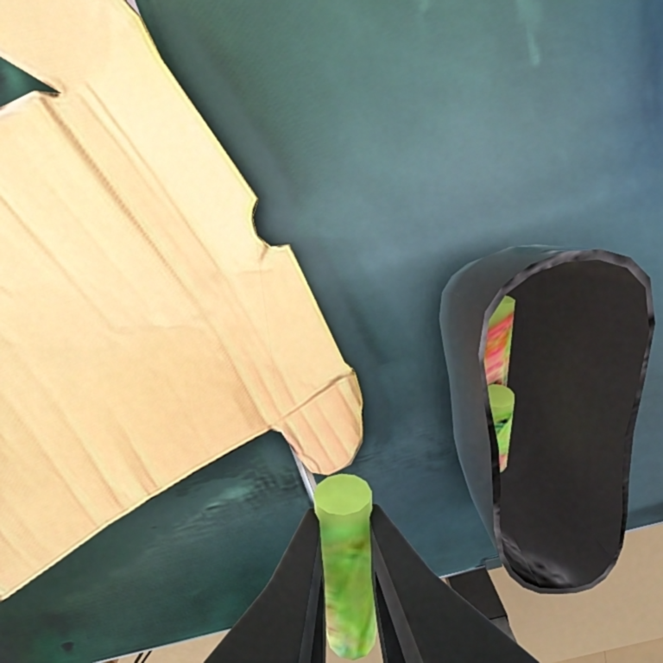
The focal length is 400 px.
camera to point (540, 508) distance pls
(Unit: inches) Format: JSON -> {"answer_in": 7.5}
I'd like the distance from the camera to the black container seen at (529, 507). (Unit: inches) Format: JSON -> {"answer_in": 7.6}
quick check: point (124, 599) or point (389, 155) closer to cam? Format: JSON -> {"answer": "point (389, 155)"}
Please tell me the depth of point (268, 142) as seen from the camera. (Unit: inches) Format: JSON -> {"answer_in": 6.4}
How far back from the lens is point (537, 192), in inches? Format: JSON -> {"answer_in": 6.8}
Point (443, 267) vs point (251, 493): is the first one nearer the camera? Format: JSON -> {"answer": true}
